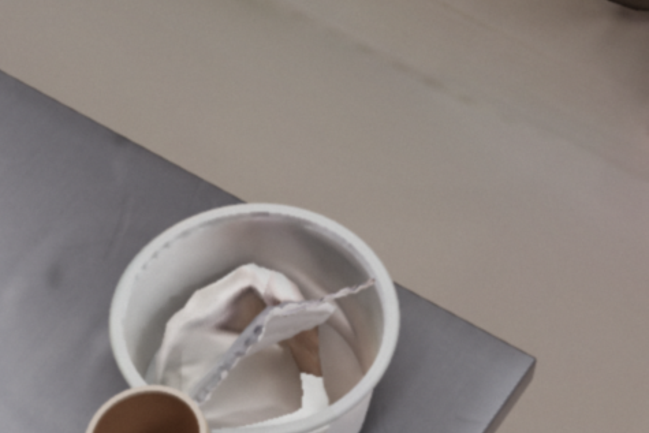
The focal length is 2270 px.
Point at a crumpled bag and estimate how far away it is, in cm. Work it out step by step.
Position in the image: (219, 348)
Endpoints: (166, 323), (322, 372)
Size in pixels = sqrt((322 - 166)**2 + (372 - 323)**2) = 164 px
Real size ~ 13.7 cm
Distance = focal length * real size / size in pixels = 2270 * 13.7 / 164 = 189.6 cm
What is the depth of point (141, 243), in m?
2.066
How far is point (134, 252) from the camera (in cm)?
206.1
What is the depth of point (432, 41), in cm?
328.9
